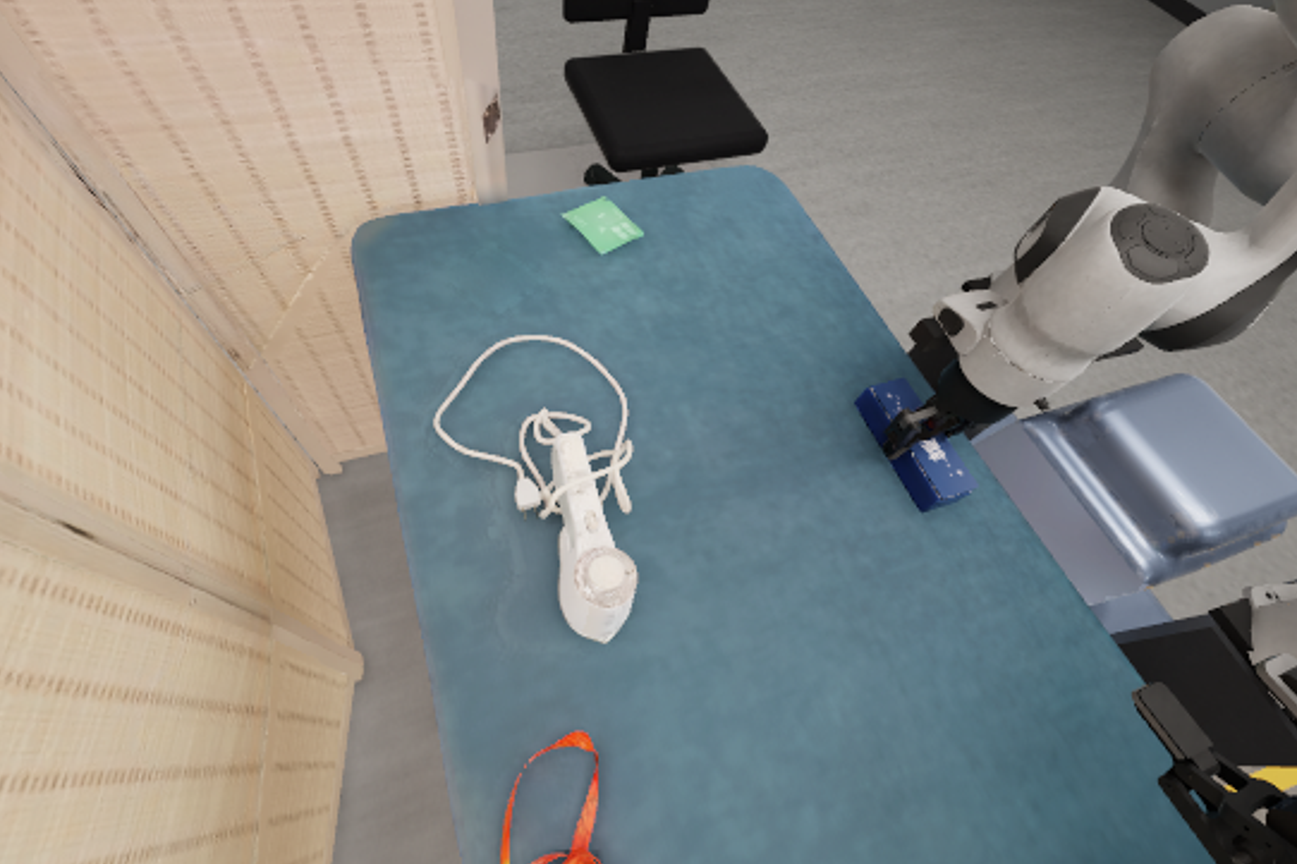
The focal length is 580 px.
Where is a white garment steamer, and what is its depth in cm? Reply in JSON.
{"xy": [599, 575], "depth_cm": 50.6}
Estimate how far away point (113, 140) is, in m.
0.682
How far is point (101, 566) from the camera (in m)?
0.507
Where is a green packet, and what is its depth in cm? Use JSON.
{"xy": [599, 228], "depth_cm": 87.5}
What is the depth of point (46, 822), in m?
0.448
